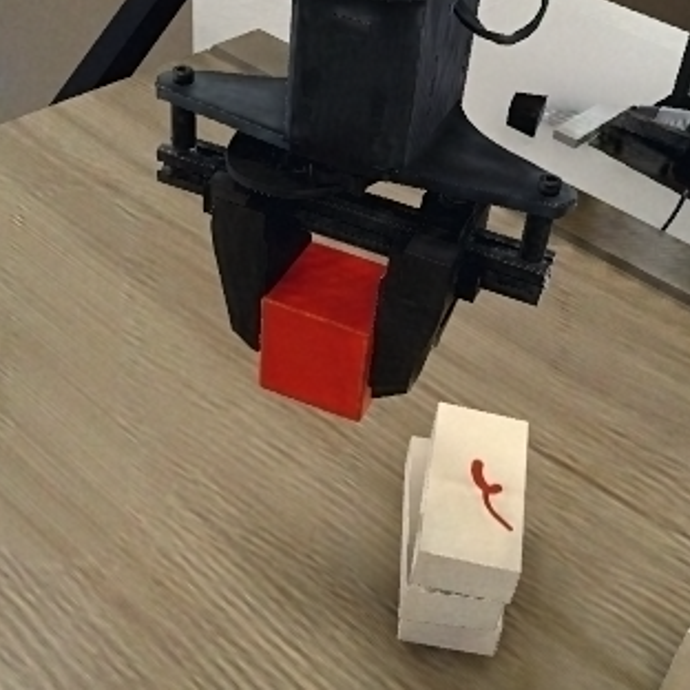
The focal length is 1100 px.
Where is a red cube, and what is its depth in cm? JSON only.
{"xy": [301, 346], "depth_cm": 27.6}
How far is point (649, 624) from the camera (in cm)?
34.3
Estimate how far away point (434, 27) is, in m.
0.226
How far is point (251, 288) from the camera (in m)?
0.274
